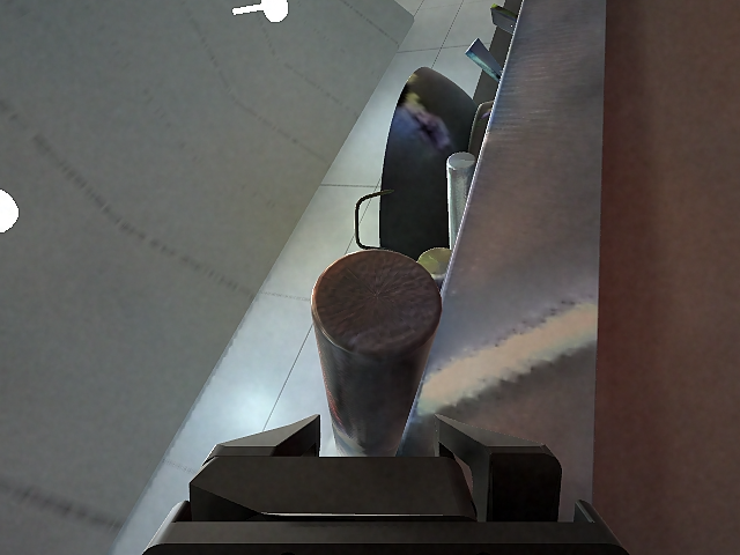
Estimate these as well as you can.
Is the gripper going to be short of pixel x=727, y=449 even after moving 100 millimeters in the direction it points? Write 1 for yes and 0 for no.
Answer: 0
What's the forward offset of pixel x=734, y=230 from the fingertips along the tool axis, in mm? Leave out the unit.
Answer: 148
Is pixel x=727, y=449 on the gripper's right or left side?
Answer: right
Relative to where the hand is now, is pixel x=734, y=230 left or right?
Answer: right
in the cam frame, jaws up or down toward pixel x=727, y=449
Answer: down
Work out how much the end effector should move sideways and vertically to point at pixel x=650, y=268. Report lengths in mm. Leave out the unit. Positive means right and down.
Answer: [218, -55]
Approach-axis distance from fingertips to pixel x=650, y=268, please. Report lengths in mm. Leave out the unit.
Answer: 141
